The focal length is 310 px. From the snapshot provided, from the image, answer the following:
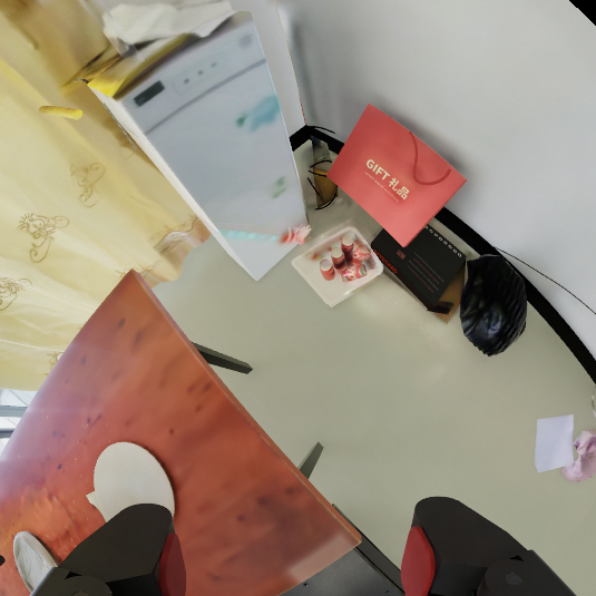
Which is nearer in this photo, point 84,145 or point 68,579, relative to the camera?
point 68,579

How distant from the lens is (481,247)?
3.691 ft

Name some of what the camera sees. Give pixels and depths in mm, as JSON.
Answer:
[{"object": "black plastic bag", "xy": [488, 312], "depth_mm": 930}, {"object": "white cabinet", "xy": [209, 95], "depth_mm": 542}, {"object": "pink cloth", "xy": [593, 445], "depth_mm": 792}, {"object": "red paper bag", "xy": [370, 166], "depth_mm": 1004}]

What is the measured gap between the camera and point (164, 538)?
0.08 m

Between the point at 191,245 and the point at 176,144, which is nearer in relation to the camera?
the point at 176,144

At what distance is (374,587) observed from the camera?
1.685 feet

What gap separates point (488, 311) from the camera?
931 mm

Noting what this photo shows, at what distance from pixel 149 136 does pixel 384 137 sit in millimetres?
747

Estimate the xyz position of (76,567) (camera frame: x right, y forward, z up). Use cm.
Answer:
(-7.3, 5.4, -8.5)

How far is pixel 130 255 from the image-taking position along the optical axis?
3.314 feet

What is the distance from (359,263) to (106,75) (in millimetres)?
1023

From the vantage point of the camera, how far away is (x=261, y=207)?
951mm

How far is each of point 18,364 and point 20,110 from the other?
0.92 meters

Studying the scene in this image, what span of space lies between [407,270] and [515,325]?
457mm

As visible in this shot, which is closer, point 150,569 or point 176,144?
point 150,569

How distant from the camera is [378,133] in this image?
948 millimetres

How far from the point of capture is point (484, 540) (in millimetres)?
76

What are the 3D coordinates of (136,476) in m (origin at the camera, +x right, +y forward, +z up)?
(-0.253, 0.383, -0.273)
